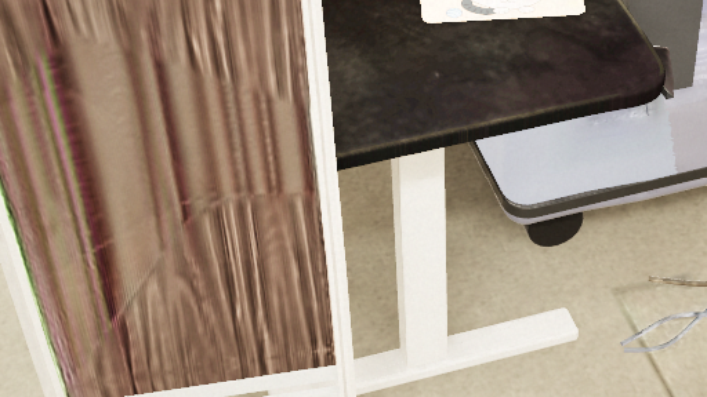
Prompt: how far is the spot at [620, 82] from the spot at [118, 166] in real life
Measure in meters.
Response: 0.8

Prompt: Tell me the distance from the viewpoint to the spot at [688, 42]. Measure in meters.
Response: 2.7

Prompt: Could you check which is nearer to the camera, the spot at [604, 203] or the spot at [118, 166]?
Response: spot at [118, 166]

Prompt: Report the depth value at the spot at [100, 372]. Measure in meters.
Response: 2.4

Prompt: distance the spot at [688, 42] and the spot at [604, 203]
Measure in meters.
Response: 0.4

Prompt: The spot at [282, 259] from the spot at [36, 116], distance? Measure in meters.
Response: 0.4

Prompt: Estimate the distance between the camera and the spot at [620, 82]. Measure in meters.
Response: 2.3

Prompt: the depth at the spot at [36, 116]? Measure in meters.
Response: 2.1

